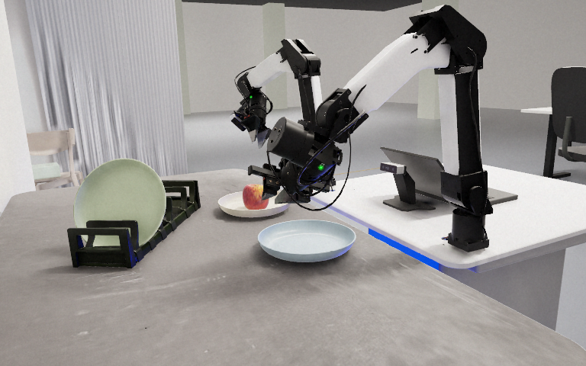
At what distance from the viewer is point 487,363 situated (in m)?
0.522

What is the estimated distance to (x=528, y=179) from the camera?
1365mm

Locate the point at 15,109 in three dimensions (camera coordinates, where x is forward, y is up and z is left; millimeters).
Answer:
(1724, 291, 1095)

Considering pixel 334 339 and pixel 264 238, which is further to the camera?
pixel 264 238

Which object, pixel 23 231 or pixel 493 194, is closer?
pixel 23 231

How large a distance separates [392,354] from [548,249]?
0.636m

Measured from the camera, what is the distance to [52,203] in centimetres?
127.2

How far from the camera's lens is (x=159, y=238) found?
93.6 centimetres

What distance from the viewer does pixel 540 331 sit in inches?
22.97

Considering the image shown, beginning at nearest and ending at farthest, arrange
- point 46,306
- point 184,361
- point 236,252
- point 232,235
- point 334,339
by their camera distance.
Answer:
point 184,361 → point 334,339 → point 46,306 → point 236,252 → point 232,235

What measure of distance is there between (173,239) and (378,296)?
1.596 feet

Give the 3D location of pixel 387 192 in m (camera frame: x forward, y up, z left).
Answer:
(1.295, -0.028, -0.282)

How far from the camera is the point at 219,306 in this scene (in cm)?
66.9

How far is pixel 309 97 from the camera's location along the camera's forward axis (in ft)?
4.350

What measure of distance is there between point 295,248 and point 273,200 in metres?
0.361

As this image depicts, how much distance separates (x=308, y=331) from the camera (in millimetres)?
598

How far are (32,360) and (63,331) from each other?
65mm
